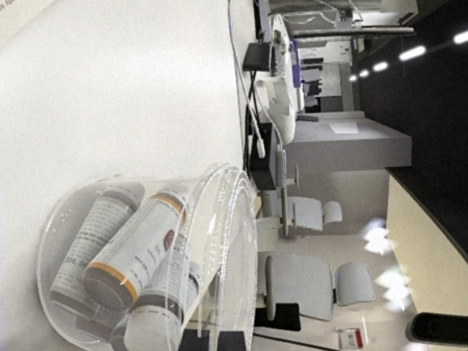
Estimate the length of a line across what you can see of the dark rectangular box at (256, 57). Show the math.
Actual span ≈ 5.2 cm
Edge pixels: (244, 57), (271, 57)
Span in the image = 271 − 244 = 27 px
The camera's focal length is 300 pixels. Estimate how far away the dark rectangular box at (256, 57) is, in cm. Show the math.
Distance from the camera = focal length × actual span ÷ span in the image = 300 × 5.2 ÷ 27 = 57.8 cm
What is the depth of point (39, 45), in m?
0.12
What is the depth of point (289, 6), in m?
0.91
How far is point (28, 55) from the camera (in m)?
0.11
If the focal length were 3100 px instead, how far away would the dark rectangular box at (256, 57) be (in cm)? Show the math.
Distance from the camera = focal length × actual span ÷ span in the image = 3100 × 5.2 ÷ 27 = 597.0 cm
